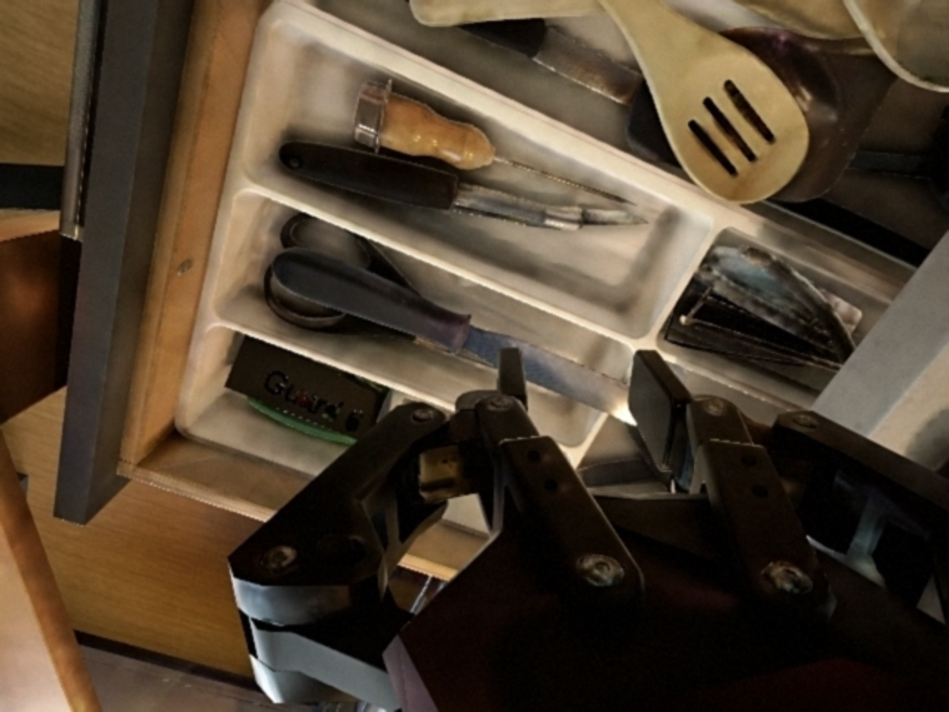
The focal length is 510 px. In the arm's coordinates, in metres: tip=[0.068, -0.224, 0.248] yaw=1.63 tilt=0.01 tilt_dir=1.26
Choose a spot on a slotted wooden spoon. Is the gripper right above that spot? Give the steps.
Slotted wooden spoon: at (651, 31)
Where the gripper would land: (525, 251)
Offset right in the image ≈ 0.052 m
Offset up in the image ≈ 0.122 m
Image right, in the arm's axes = (cos(yaw), sin(yaw)) = (cos(1.63), sin(1.63)) = (-0.059, 0.998)
Image up, in the arm's axes = (-sin(yaw), cos(yaw)) = (-0.998, -0.059)
Move = offset right × image right + offset up × image up = 0.052 × (-0.059, 0.998) + 0.122 × (-0.998, -0.059) = (-0.125, 0.045) m
Goal = tip + move = (0.068, -0.224) + (-0.125, 0.045) = (-0.057, -0.179) m
Distance to move = √((-0.125)² + 0.045²) = 0.133 m
Lined up (within 0.02 m)? 0.133 ≥ 0.02, so no
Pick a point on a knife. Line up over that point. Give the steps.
Knife: at (399, 301)
Where the gripper would land: (525, 251)
Offset right in the image ≈ -0.084 m
Offset up in the image ≈ -0.026 m
Image right, in the arm's axes = (cos(yaw), sin(yaw)) = (cos(1.63), sin(1.63)) = (-0.059, 0.998)
Image up, in the arm's axes = (-sin(yaw), cos(yaw)) = (-0.998, -0.059)
Move = offset right × image right + offset up × image up = -0.084 × (-0.059, 0.998) + (-0.026) × (-0.998, -0.059) = (0.031, -0.082) m
Goal = tip + move = (0.068, -0.224) + (0.031, -0.082) = (0.099, -0.306) m
Distance to move = √(0.031² + (-0.082)²) = 0.088 m
Lined up already (within 0.02 m)? 0.088 ≥ 0.02, so no
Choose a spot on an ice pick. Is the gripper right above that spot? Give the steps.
Ice pick: at (399, 125)
Where the gripper would land: (525, 251)
Offset right in the image ≈ -0.080 m
Offset up in the image ≈ 0.078 m
Image right, in the arm's axes = (cos(yaw), sin(yaw)) = (cos(1.63), sin(1.63)) = (-0.059, 0.998)
Image up, in the arm's axes = (-sin(yaw), cos(yaw)) = (-0.998, -0.059)
Move = offset right × image right + offset up × image up = -0.080 × (-0.059, 0.998) + 0.078 × (-0.998, -0.059) = (-0.073, -0.084) m
Goal = tip + move = (0.068, -0.224) + (-0.073, -0.084) = (-0.005, -0.308) m
Distance to move = √((-0.073)² + (-0.084)²) = 0.111 m
Lined up (within 0.02 m)? 0.111 ≥ 0.02, so no
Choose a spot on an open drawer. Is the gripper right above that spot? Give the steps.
Open drawer: at (174, 171)
Where the gripper would land: (525, 251)
Offset right in the image ≈ -0.187 m
Offset up in the image ≈ 0.055 m
Image right, in the arm's axes = (cos(yaw), sin(yaw)) = (cos(1.63), sin(1.63)) = (-0.059, 0.998)
Image up, in the arm's axes = (-sin(yaw), cos(yaw)) = (-0.998, -0.059)
Move = offset right × image right + offset up × image up = -0.187 × (-0.059, 0.998) + 0.055 × (-0.998, -0.059) = (-0.044, -0.190) m
Goal = tip + move = (0.068, -0.224) + (-0.044, -0.190) = (0.024, -0.414) m
Distance to move = √((-0.044)² + (-0.190)²) = 0.195 m
Lined up (within 0.02 m)? 0.195 ≥ 0.02, so no
